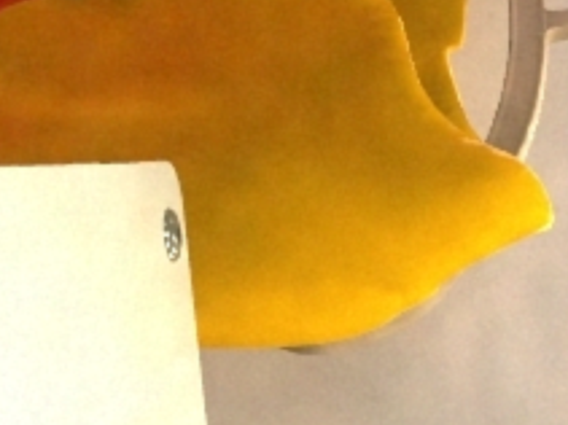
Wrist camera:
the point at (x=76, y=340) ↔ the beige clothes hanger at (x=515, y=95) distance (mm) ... 330
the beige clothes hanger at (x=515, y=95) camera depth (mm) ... 586
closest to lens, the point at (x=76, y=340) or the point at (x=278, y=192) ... point at (x=76, y=340)
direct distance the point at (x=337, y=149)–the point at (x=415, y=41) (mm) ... 190
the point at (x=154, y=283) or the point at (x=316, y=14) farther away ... point at (x=316, y=14)
